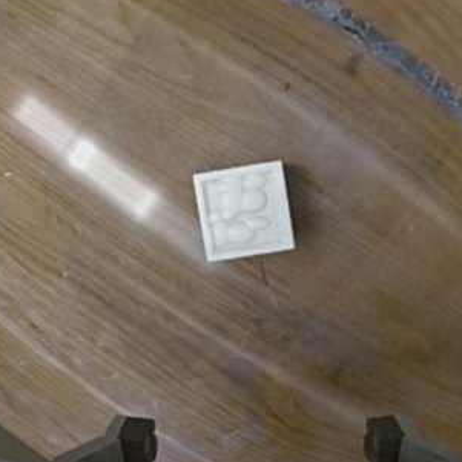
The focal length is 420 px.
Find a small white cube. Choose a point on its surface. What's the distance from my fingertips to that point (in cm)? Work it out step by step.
Where the fingertips would meet: pixel (260, 434), depth ≈ 14.0 cm
Small white cube: pixel (257, 224), depth ≈ 24.9 cm
Forward = object depth − fingertip depth = 24.9 − 14.0 = 10.9 cm
Right of the fingertips ≈ -0.1 cm
Down from the fingertips ≈ -7.4 cm
Total distance = √(forward² + right² + down²) = √(10.9² + (-0.1)² + (-7.4)²) = 13.2 cm
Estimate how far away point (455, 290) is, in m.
0.31
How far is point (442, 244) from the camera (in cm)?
30.9
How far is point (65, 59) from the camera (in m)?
0.29
